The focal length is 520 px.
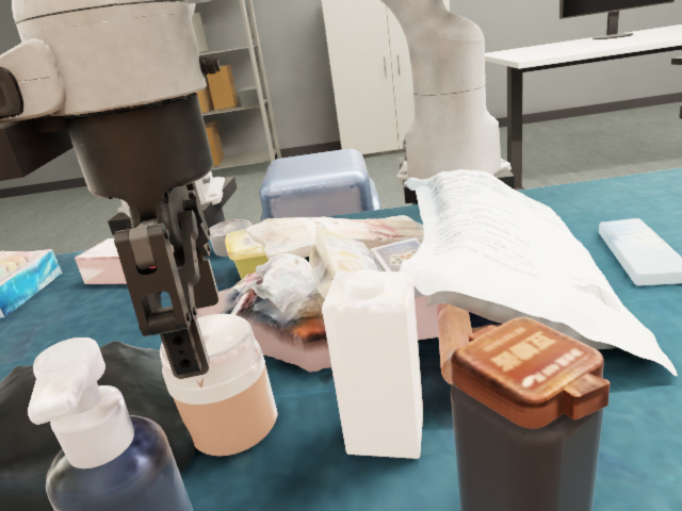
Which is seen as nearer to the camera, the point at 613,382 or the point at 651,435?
the point at 651,435

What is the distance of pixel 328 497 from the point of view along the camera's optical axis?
0.334 m

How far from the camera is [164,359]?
1.170ft

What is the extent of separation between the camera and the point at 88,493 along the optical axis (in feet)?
0.668

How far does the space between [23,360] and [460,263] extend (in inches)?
18.15

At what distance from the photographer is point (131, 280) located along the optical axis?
0.884 ft

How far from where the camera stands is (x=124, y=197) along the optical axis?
28.7cm

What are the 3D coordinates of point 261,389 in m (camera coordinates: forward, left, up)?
(0.380, 0.058, -0.098)

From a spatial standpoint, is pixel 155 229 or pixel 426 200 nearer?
pixel 155 229

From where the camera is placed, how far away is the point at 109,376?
39.7 cm

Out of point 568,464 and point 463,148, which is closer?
point 568,464

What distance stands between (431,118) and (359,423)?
56.1cm

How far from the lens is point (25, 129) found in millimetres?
278

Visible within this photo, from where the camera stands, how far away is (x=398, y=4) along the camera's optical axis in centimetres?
74.7

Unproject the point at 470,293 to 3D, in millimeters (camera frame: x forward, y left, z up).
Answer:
(373, -93, -27)

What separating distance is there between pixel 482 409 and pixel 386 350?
88 millimetres

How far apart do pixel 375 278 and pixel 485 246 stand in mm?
136
